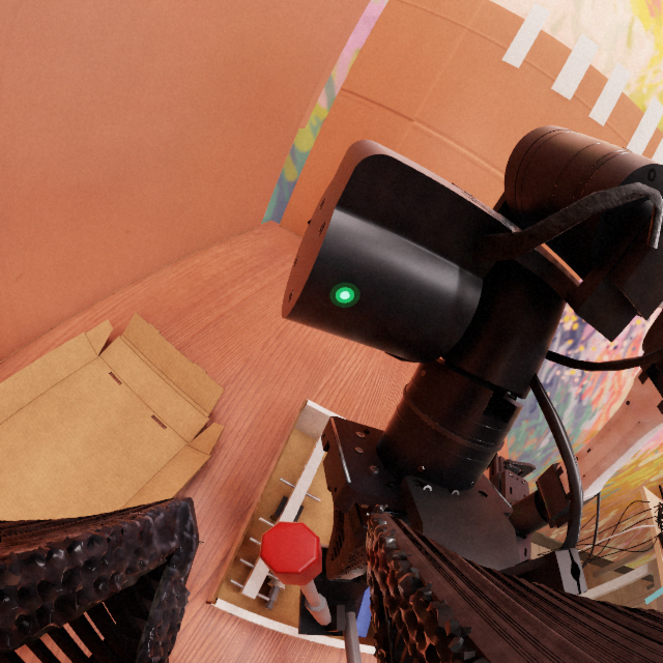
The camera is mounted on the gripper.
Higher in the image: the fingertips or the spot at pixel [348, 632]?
The fingertips
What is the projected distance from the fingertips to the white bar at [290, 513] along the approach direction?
234 mm
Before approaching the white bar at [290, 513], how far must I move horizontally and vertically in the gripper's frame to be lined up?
Left: 32 mm, then down: 162 mm
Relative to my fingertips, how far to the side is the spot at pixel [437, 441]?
Right: 57 mm
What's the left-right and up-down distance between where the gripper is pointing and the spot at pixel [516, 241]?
Right: 66 mm, then up: 74 mm
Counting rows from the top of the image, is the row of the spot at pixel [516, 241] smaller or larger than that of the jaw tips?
Smaller
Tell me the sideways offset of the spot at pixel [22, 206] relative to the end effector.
Left: 323 mm
